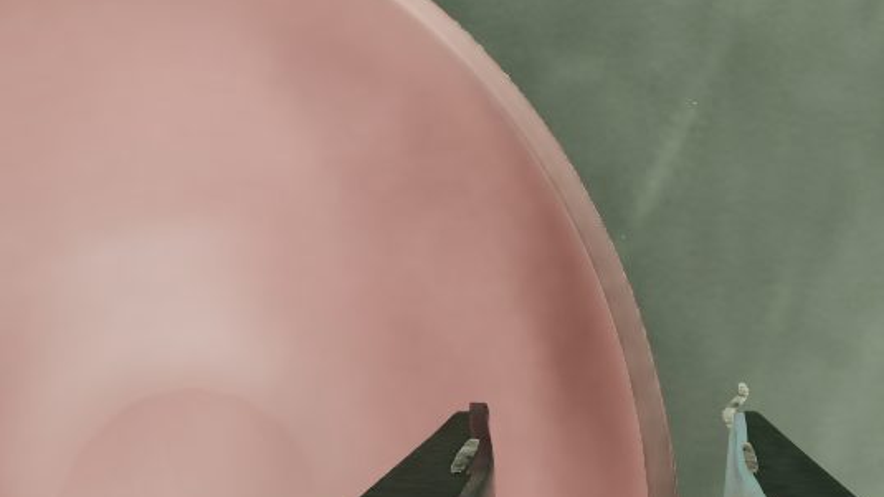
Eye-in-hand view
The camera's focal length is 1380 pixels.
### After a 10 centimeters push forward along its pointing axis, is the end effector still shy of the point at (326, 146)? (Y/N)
N

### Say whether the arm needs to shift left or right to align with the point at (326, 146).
left

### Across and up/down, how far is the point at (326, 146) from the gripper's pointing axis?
left: 3.8 centimeters, up: 1.1 centimeters

